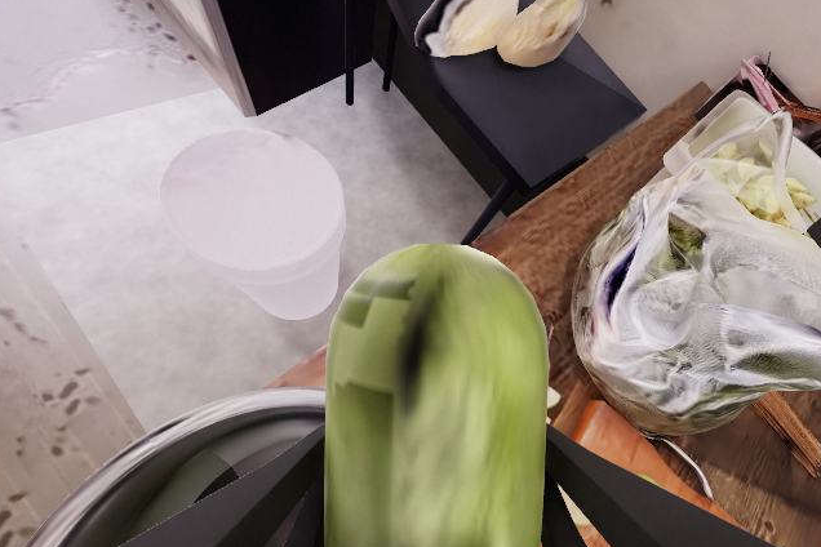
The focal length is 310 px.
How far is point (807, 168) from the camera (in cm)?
46.8
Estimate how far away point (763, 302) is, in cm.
37.8
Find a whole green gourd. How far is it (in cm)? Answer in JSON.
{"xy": [473, 425], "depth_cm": 6.2}
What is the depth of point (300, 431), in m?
0.277
